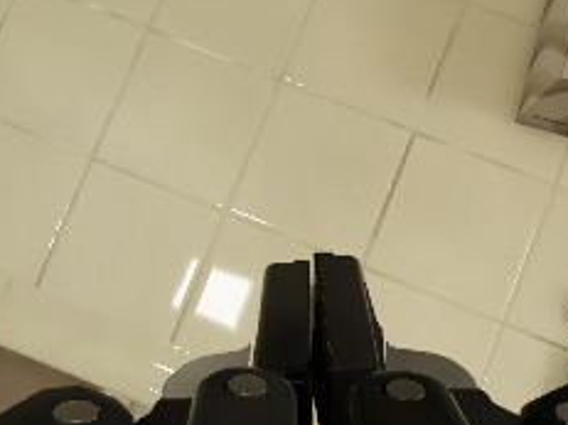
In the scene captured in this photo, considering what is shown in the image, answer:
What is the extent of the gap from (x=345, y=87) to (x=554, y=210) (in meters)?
0.182

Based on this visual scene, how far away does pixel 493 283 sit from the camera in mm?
773

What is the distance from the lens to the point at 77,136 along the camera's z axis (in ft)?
2.592

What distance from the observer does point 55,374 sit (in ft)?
5.472

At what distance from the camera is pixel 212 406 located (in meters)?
0.113

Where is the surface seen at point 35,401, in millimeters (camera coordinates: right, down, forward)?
(-28, 21, 114)

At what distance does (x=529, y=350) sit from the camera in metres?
0.766

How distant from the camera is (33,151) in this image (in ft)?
2.586

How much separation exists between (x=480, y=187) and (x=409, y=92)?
91 mm

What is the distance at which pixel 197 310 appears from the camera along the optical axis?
0.771 m

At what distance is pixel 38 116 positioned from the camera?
792mm

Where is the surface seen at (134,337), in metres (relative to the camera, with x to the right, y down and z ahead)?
(-0.112, 0.093, 0.768)

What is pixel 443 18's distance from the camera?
0.803 meters

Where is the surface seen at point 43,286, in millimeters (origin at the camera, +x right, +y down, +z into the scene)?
(-182, 56, 773)
